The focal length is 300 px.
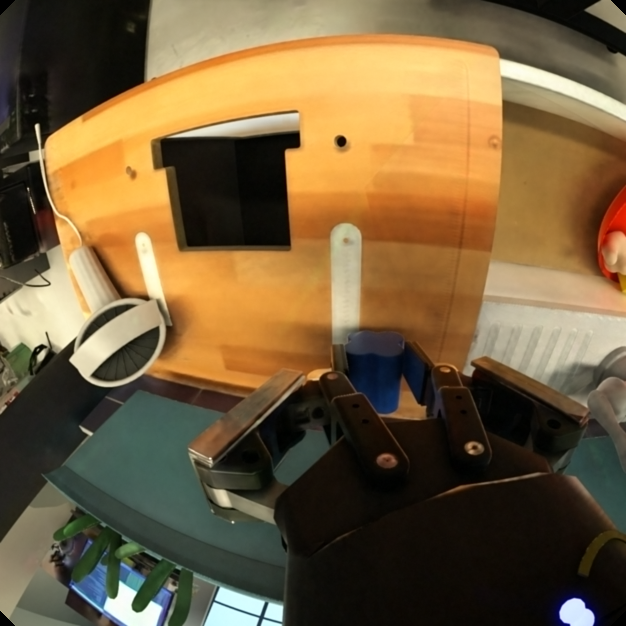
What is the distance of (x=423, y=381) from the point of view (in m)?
0.13

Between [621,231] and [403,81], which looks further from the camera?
[621,231]

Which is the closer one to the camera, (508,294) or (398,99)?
(398,99)

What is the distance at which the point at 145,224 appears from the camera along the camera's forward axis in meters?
0.20

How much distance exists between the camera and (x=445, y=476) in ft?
0.22

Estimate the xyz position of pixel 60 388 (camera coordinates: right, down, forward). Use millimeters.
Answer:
(-244, 73, 208)

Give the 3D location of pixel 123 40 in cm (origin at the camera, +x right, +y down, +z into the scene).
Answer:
(-53.0, -76.5, 45.8)

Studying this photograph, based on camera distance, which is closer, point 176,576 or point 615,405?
point 615,405

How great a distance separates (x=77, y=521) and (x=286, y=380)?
0.21 m

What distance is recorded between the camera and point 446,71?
4.46 inches

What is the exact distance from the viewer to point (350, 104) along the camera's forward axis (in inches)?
5.37

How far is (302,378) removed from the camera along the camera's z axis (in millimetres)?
120

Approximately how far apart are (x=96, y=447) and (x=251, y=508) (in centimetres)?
18.0

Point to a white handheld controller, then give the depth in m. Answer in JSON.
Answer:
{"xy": [122, 340], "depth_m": 0.199}

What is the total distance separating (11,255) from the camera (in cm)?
35.2

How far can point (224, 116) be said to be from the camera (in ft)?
0.50

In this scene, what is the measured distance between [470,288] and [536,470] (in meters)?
0.13

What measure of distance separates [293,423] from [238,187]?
1.741 ft
